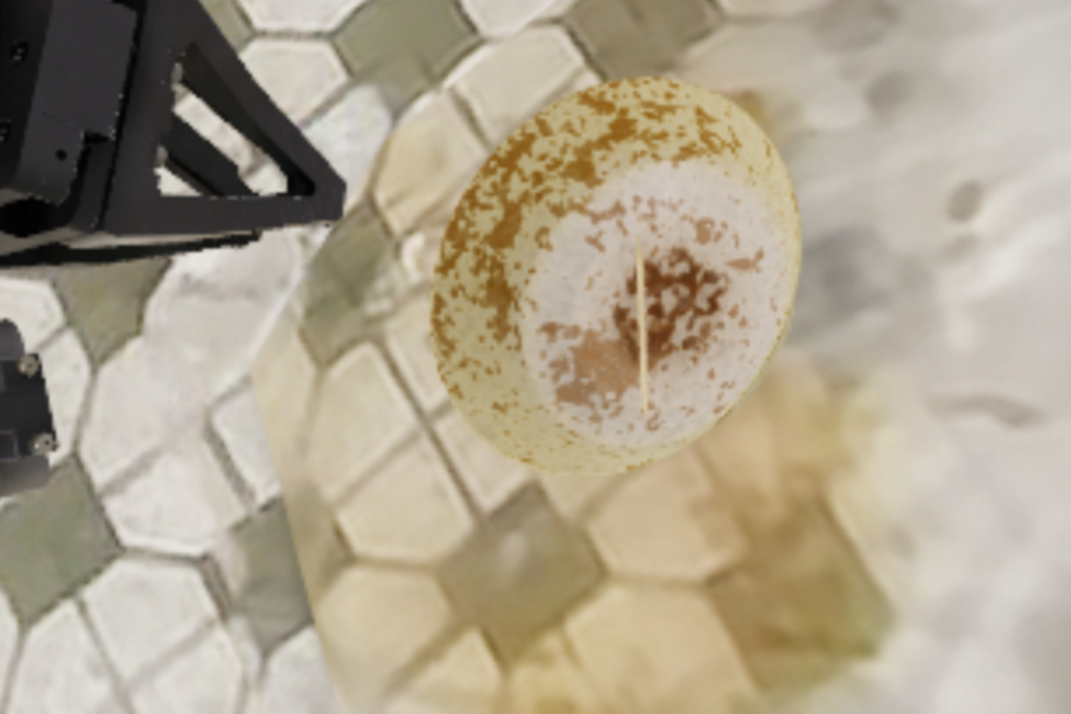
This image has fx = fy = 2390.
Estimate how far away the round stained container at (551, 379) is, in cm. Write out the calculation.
True span ≈ 11.3 cm
Edges: (616, 81), (616, 475)
Span in the image = 475 - 81 = 394 px
Depth = focal length · true span / span in the image = 2390 · 11.3 / 394 = 68.5 cm
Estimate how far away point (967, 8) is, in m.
0.67
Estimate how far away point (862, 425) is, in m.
0.65
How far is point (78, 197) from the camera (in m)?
0.54
